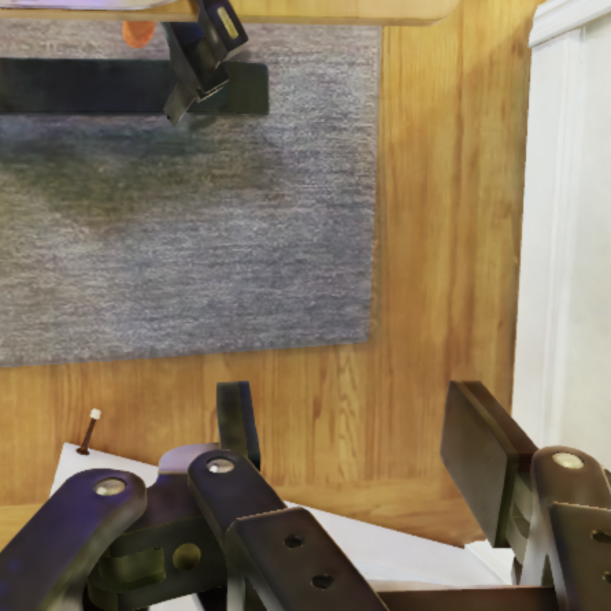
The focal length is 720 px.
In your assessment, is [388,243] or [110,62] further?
[388,243]

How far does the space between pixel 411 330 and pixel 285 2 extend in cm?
93.1

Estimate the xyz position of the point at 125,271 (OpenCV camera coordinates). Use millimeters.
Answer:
(-306, -56, 1202)

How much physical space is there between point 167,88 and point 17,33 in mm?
256

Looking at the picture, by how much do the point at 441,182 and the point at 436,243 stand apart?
0.352 feet

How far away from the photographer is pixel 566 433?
125.5cm

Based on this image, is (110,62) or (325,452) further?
(325,452)

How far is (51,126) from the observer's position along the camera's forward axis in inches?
45.30

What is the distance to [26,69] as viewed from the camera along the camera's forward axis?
1.062 metres

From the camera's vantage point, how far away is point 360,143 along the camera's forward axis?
1.283 metres

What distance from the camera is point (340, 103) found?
4.154 ft

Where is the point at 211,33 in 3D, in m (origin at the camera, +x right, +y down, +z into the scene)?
(-0.059, -0.167, 0.453)

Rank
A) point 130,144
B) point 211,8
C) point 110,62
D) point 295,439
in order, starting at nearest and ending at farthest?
point 211,8
point 110,62
point 130,144
point 295,439

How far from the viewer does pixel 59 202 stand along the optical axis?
1.165 metres

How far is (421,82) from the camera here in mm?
1305

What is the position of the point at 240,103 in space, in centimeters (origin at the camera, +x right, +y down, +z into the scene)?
(-10.5, -31.7, 115.3)

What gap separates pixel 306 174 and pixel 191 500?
1.174 metres

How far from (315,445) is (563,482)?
1230mm

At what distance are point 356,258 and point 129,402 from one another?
1.568 feet

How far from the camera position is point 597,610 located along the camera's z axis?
84 millimetres

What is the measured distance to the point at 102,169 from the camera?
46.33 inches

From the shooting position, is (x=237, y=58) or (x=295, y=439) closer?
(x=237, y=58)

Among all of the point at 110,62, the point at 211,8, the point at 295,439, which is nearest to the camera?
the point at 211,8
